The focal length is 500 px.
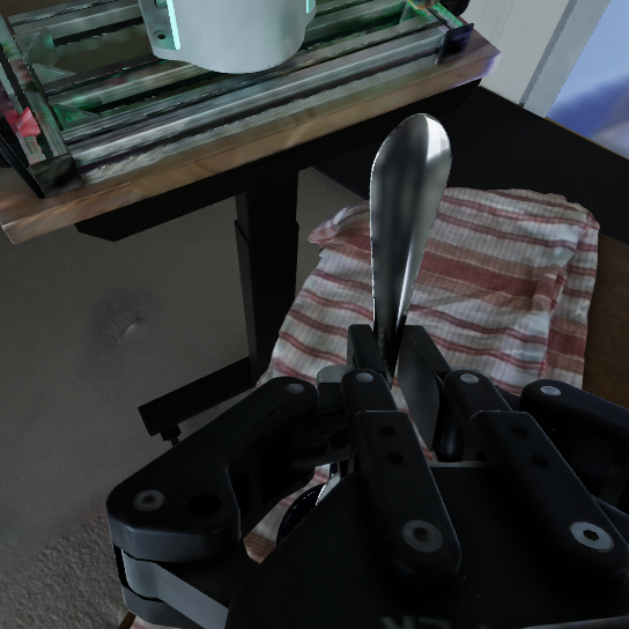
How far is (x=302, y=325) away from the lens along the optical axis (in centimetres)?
48.2

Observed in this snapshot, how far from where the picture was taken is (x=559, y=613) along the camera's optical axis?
2.67 inches

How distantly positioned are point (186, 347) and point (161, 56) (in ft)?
3.014

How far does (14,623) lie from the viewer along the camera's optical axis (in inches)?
38.32

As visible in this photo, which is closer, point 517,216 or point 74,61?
point 517,216

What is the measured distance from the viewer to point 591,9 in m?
1.646

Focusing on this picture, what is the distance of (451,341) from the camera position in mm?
486

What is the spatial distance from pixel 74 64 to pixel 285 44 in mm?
262

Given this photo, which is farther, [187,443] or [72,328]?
[72,328]

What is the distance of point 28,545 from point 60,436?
25.9 centimetres

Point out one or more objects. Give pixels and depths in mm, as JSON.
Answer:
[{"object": "silver spoon", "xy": [411, 191], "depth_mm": 145}]

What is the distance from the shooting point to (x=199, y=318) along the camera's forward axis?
1403 millimetres

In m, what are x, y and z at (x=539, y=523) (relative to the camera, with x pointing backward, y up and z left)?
(-0.078, -0.033, -0.036)

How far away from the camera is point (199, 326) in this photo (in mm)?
1389

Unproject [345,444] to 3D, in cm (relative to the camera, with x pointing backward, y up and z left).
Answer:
(-12.6, -3.4, -0.8)

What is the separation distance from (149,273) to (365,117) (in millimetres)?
1021

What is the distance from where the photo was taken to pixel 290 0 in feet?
1.688

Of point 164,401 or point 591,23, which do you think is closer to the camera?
point 164,401
